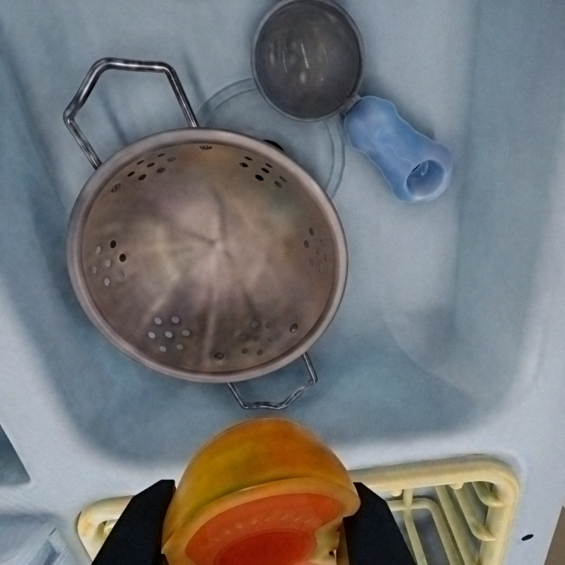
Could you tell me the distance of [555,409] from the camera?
156mm

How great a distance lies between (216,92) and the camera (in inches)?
6.21

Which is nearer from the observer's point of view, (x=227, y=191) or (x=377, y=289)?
(x=227, y=191)

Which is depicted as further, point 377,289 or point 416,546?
point 416,546

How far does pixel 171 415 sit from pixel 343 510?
0.113 meters

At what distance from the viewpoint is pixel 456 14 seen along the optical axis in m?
0.148

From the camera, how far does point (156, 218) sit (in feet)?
0.547

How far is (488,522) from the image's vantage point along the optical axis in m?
0.184

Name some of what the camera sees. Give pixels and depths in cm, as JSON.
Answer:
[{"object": "metal colander", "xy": [176, 227], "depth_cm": 17.2}, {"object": "yellow basket", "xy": [502, 498], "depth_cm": 17.0}]

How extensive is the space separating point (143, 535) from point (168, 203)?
4.53 inches

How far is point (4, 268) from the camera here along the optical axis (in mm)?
130

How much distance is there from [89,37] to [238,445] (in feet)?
0.489

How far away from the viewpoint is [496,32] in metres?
0.135

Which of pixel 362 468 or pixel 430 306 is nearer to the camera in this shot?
pixel 362 468

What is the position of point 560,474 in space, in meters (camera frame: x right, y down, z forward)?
(0.117, 0.081, 0.173)

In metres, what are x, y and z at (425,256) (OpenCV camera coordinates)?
(0.067, -0.012, 0.192)

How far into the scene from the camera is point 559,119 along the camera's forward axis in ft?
0.380

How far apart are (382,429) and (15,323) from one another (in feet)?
0.462
